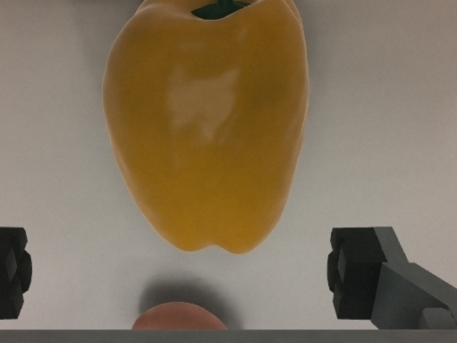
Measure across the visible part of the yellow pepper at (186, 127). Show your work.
True size ≈ 6.8 cm
Edge pixels: (107, 127), (304, 127)
Size in pixels = 304 - 107 = 197 px
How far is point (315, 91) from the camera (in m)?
0.266
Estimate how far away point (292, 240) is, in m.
0.310
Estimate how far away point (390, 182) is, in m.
0.290
